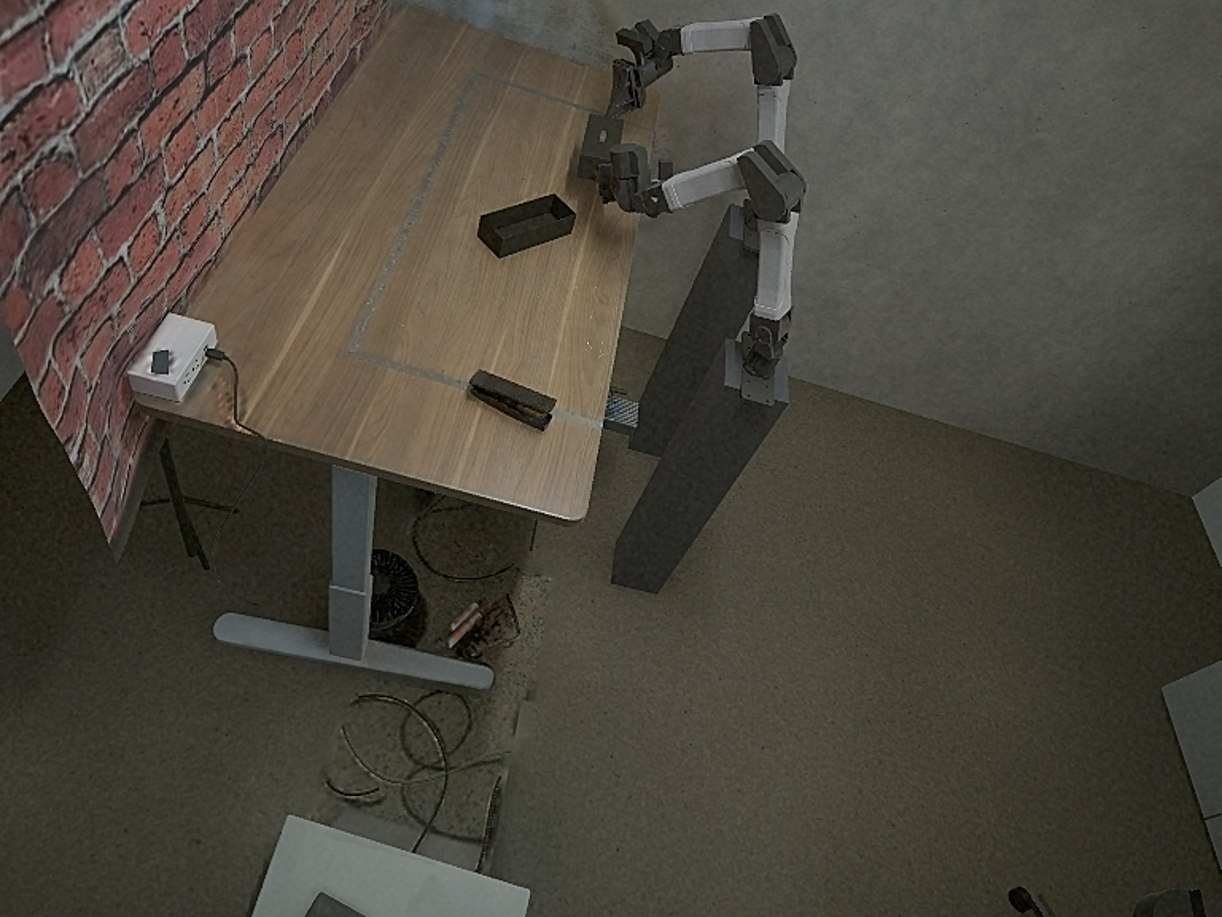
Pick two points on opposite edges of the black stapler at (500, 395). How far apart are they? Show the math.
True size ≈ 15.7 cm
Edges: (467, 382), (552, 416)
Apparent size = √((552 - 467)² + (416 - 382)²) = 92 px
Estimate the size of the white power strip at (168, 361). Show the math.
True size ≈ 14.4 cm
Edges: (148, 394), (196, 320)
Apparent size = √((196 - 148)² + (394 - 320)²) = 88 px
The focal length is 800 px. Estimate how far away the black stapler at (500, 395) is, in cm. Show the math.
Depth = focal length · true size / apparent size = 800 · 15.7 / 92 = 136.5 cm
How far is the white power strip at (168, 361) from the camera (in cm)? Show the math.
Depth = focal length · true size / apparent size = 800 · 14.4 / 88 = 130.9 cm
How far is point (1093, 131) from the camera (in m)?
2.185
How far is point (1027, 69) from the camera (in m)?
2.085
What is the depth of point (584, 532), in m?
2.351
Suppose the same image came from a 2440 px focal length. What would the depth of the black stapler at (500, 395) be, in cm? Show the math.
Depth = focal length · true size / apparent size = 2440 · 15.7 / 92 = 416.4 cm
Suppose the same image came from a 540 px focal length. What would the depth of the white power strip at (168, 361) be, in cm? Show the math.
Depth = focal length · true size / apparent size = 540 · 14.4 / 88 = 88.4 cm
